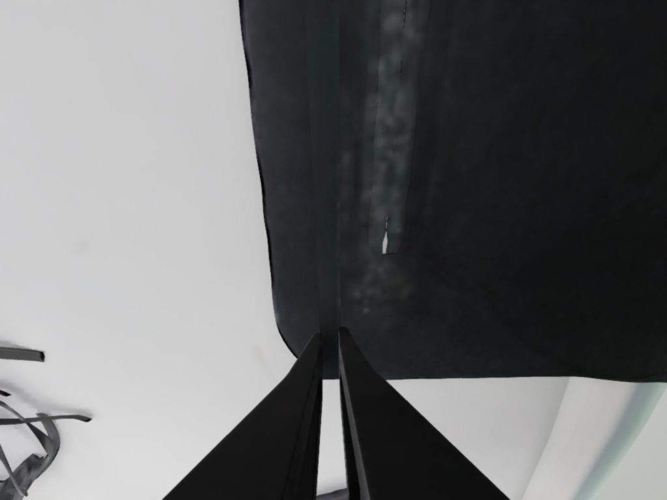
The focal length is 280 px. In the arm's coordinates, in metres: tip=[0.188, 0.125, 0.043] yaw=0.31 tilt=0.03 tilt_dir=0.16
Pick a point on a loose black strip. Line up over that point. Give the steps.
Loose black strip: at (14, 422)
Where the gripper would land: (328, 292)
Offset right in the image ~ -0.186 m
Offset up in the image ~ -0.077 m
Image right, in the arm's axes = (cos(yaw), sin(yaw)) = (cos(0.31), sin(0.31)) = (0.952, 0.305)
Image up, in the arm's axes = (-sin(yaw), cos(yaw)) = (-0.305, 0.952)
Move = offset right * image right + offset up * image up = -0.186 * (0.952, 0.305) + (-0.077) * (-0.305, 0.952) = (-0.154, -0.130) m
Goal = tip + move = (0.188, 0.125) + (-0.154, -0.130) = (0.034, -0.005) m
Length of the move = sqrt((-0.154)**2 + (-0.130)**2) = 0.202 m
Lined up to begin with (within 0.02 m)? 0.202 >= 0.02, so no
